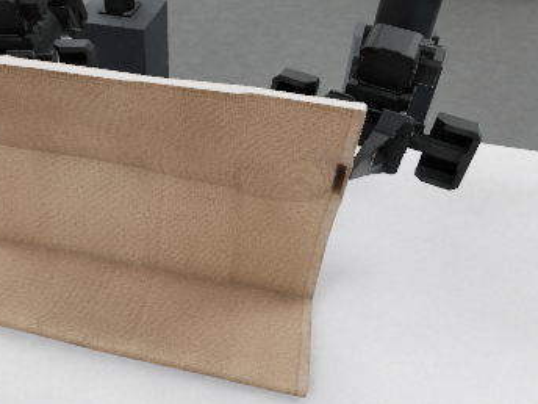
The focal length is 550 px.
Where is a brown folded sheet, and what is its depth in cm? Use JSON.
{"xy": [141, 185], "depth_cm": 50.0}
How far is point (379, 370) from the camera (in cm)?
46.1
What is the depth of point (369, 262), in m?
0.55
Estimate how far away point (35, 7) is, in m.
0.54
